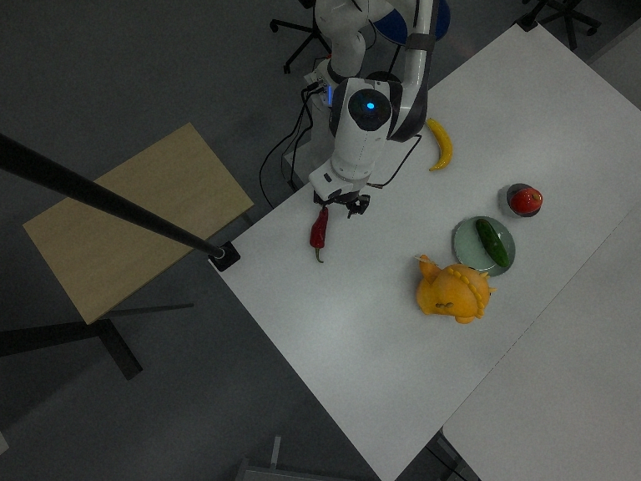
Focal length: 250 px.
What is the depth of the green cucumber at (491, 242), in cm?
75.4
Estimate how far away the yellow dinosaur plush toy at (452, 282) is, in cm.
61.8
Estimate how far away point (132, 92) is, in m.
1.692
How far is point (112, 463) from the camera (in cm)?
125.9
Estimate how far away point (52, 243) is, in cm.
78.9
